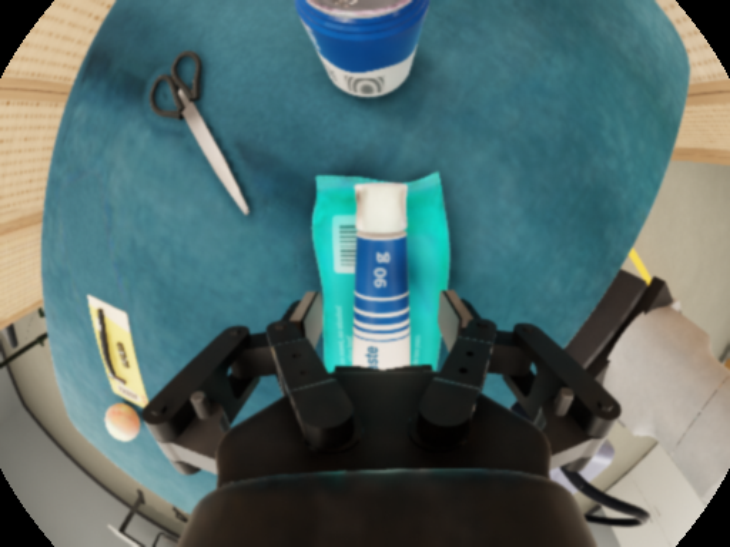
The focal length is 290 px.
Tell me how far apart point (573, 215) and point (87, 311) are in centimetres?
61.1

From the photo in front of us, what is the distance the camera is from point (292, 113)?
0.198 metres

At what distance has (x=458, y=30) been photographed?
0.167 metres

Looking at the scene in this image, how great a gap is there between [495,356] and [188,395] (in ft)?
0.356

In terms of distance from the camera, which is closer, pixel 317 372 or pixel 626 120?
pixel 317 372

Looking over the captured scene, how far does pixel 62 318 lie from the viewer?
0.286 metres

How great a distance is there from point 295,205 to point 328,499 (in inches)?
8.66

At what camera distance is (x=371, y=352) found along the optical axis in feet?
0.624

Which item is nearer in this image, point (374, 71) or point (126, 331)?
point (374, 71)

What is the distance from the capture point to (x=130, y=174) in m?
0.214

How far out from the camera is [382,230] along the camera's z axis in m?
0.154

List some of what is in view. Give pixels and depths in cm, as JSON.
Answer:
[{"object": "scissors", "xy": [213, 153], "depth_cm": 20.2}, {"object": "yellow razor package", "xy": [121, 342], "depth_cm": 27.9}]

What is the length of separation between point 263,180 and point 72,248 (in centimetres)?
32.7

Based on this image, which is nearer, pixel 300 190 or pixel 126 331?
pixel 300 190

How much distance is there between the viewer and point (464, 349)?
82 millimetres

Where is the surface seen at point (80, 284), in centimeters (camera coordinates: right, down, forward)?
(-40.3, 1.5, 26.0)

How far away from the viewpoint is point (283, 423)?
6.2cm

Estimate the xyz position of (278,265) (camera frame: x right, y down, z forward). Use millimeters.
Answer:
(-74, -7, 238)
